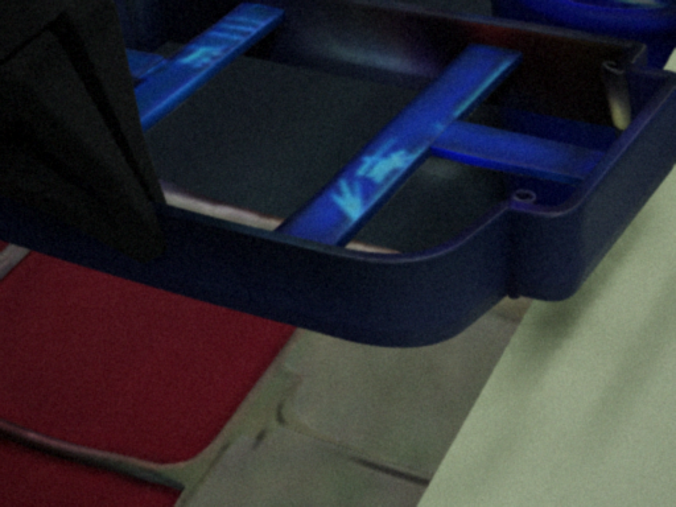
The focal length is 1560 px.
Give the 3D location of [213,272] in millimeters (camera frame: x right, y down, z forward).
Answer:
(-38, 6, 473)

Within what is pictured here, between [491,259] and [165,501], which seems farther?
[165,501]

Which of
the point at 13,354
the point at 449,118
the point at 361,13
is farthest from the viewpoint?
the point at 13,354

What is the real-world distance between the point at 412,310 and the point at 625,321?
101 millimetres

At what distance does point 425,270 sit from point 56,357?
0.635 meters

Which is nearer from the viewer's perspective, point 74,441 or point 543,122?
point 74,441

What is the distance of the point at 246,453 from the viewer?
951 millimetres

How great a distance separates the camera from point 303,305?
46.1 centimetres

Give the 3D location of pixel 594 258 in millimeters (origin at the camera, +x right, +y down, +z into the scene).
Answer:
(78, 1, 471)

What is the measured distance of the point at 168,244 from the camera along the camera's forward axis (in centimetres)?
47.7

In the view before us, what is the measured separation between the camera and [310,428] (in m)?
0.964

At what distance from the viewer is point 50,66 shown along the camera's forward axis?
0.441m

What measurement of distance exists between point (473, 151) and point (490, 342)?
1.726ft

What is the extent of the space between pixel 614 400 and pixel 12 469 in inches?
22.03

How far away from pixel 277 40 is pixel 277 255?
0.573ft

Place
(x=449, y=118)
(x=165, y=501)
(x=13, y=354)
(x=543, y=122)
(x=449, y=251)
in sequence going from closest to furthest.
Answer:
(x=449, y=251), (x=449, y=118), (x=165, y=501), (x=13, y=354), (x=543, y=122)

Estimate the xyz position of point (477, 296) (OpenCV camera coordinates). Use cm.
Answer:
(4.1, 1.3, 45.5)

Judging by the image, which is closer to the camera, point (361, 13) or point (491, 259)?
point (491, 259)

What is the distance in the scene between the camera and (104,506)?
93.6cm

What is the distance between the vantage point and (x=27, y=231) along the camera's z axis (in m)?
0.513

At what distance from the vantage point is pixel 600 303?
523mm

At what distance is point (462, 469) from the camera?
470 mm

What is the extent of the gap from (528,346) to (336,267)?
0.093m
